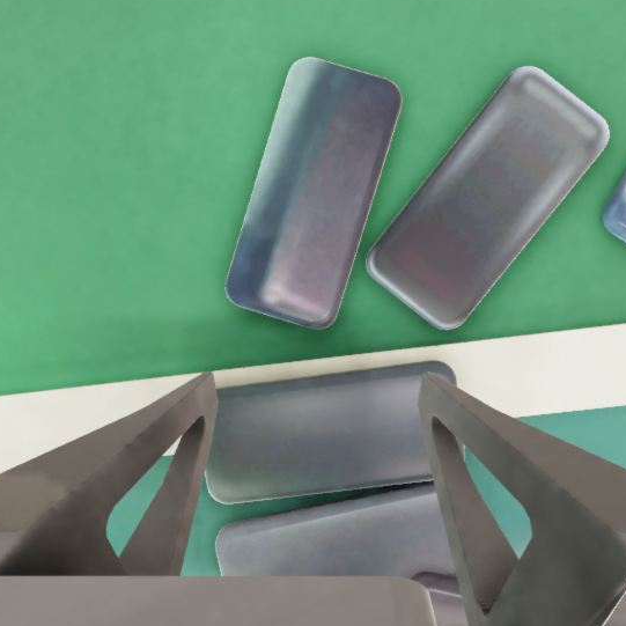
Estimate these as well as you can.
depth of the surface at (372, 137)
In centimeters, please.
The range from the camera to the surface at (372, 137) is 16.7cm.

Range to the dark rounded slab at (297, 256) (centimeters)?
Looking through the camera, the dark rounded slab at (297, 256) is about 16.6cm away.

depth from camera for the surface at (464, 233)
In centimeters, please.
From the viewpoint of this photo, the surface at (464, 233) is 16.3cm away.

